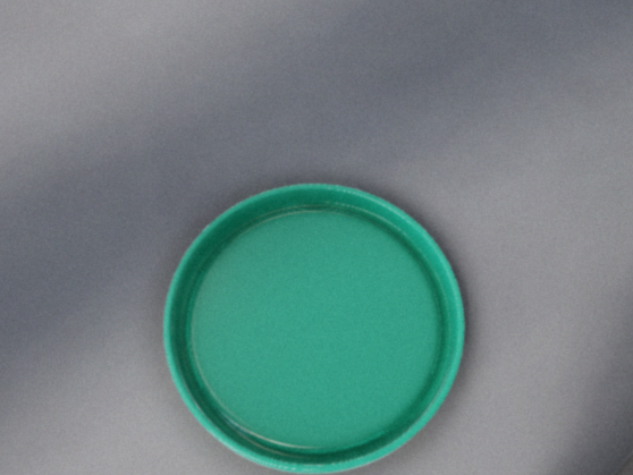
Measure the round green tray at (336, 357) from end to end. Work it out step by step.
Physical size ≈ 9.2 cm
Endpoints: (209, 431), (418, 223)
Apparent size = √((418 - 209)² + (431 - 223)²) = 295 px
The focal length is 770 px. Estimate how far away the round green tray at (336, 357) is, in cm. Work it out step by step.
Depth = focal length × physical size / apparent size = 770 × 9.2 / 295 = 24.0 cm
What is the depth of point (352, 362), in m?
0.233
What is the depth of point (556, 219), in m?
0.259
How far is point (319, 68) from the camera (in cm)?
28.2
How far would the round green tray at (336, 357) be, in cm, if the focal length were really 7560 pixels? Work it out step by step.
Depth = focal length × physical size / apparent size = 7560 × 9.2 / 295 = 235.8 cm
